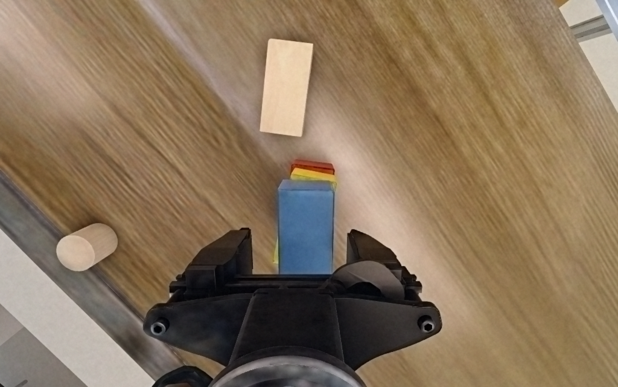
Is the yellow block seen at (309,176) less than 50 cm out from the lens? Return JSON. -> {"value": true}
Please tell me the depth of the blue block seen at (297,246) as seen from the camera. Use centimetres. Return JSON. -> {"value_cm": 17.8}
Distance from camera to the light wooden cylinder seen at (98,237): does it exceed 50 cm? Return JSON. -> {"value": false}
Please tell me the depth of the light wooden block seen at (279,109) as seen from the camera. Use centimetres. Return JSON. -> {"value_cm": 22.1}
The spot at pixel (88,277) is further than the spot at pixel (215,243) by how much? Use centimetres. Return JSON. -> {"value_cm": 13.0}
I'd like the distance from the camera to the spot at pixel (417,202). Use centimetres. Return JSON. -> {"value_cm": 26.3}
